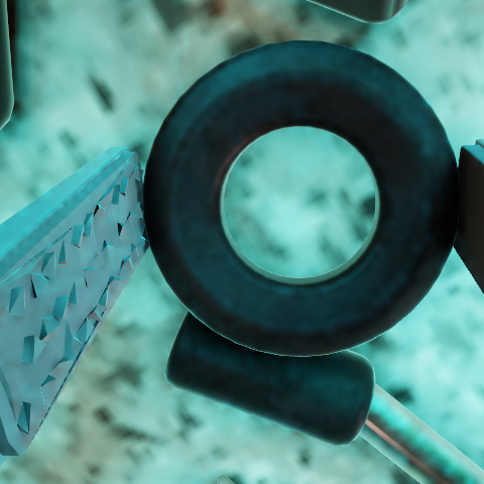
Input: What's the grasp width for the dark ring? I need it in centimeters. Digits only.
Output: 5.8
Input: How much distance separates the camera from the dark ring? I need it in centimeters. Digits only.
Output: 8.6
